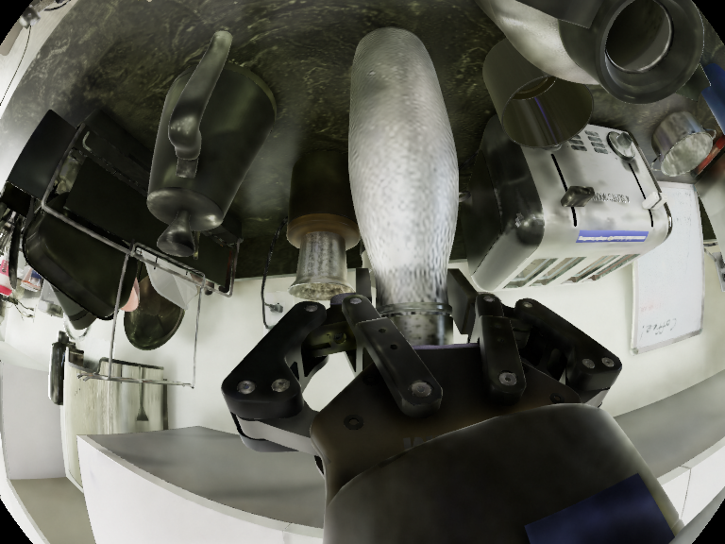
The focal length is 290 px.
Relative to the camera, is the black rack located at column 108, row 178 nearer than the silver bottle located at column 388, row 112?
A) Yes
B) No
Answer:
B) No
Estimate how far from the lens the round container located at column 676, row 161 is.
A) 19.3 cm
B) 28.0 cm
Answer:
B) 28.0 cm
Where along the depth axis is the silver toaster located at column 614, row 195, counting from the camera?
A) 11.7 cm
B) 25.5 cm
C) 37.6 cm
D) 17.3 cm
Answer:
B) 25.5 cm
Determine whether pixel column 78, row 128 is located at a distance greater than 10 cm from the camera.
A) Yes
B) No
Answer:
A) Yes
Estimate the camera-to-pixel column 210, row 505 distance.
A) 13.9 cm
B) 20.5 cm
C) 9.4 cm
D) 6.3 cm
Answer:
B) 20.5 cm
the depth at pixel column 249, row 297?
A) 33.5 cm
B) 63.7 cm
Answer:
B) 63.7 cm
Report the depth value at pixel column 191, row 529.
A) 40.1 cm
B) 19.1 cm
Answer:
B) 19.1 cm
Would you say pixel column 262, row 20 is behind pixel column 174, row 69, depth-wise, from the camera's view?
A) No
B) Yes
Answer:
A) No
